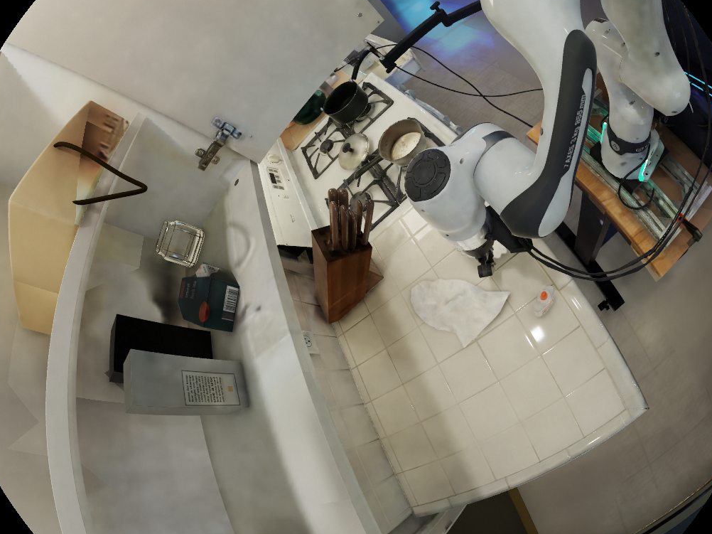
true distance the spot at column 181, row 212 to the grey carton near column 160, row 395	0.409m
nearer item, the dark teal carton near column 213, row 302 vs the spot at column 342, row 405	The dark teal carton near column 213, row 302
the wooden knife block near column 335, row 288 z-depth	0.736m
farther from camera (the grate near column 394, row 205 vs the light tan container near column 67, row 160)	The grate
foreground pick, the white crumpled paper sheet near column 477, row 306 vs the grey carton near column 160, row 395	The grey carton
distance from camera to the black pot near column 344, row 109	0.998m
